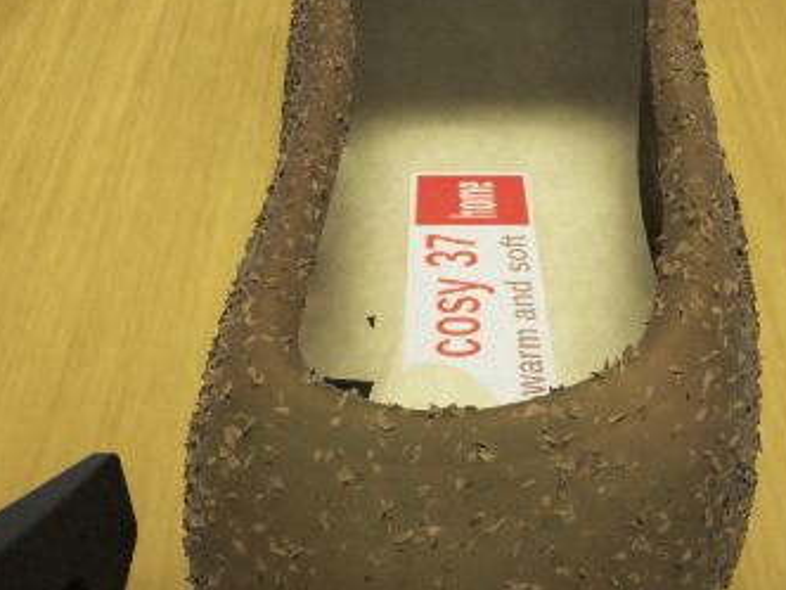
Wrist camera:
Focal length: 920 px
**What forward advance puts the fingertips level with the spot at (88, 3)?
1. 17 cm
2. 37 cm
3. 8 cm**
1.

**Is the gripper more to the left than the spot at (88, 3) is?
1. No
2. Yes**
1.

